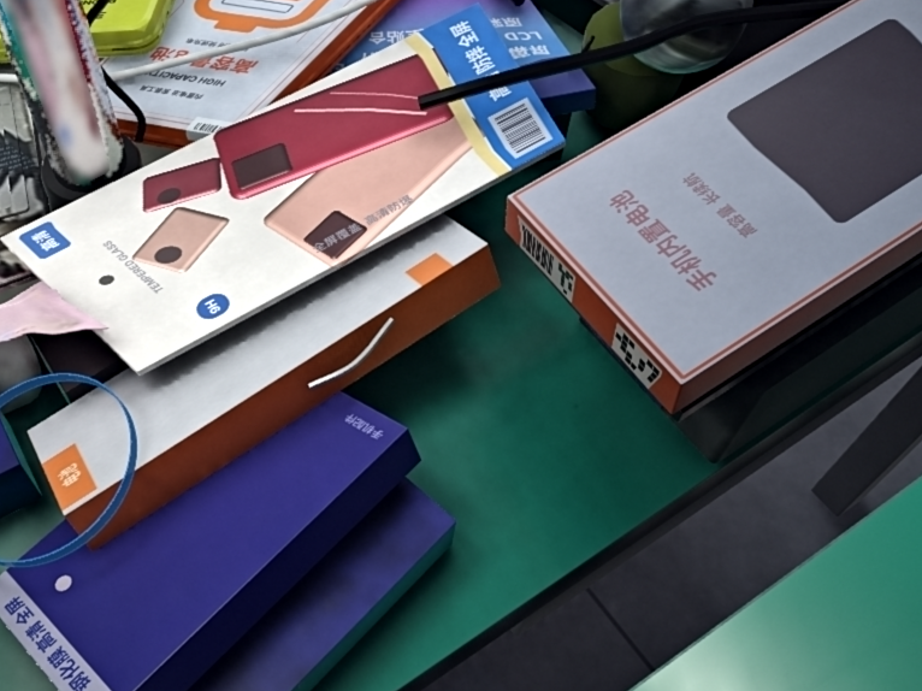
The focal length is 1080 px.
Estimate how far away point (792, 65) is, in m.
0.40
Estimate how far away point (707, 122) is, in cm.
38.9
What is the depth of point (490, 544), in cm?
41.9
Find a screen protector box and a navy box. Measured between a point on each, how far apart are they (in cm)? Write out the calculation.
Screen protector box: pixel (330, 185), depth ≈ 43.5 cm
Navy box: pixel (112, 672), depth ≈ 35.0 cm
Offset in the image plane ≈ 18.5 cm
Depth offset = 43.5 - 35.0 = 8.5 cm
Straight-line distance = √(offset in the image plane² + depth offset²) = √(18.5² + 8.5²) = 20.4 cm
